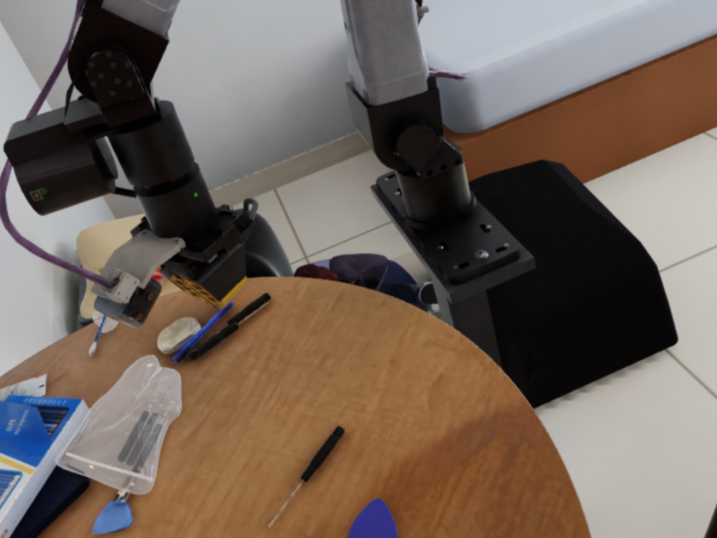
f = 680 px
How much distance lies between the spot at pixel 316,236 and the clear zip bag at 127,415, point to point?
(a) 1.56 metres
(b) 3.04 metres
(a)
whats closer to the camera the clear zip bag at 127,415 or the spot at pixel 431,71
(a) the spot at pixel 431,71
(b) the clear zip bag at 127,415
(b)
Find the depth of the spot at pixel 455,378.
(a) 0.25 metres
(b) 0.12 metres
(c) 0.51 metres
(d) 1.04 metres
(c)
Which one is closer up, the spot at pixel 591,338 or the spot at pixel 316,236?
(a) the spot at pixel 591,338
(b) the spot at pixel 316,236
(a)
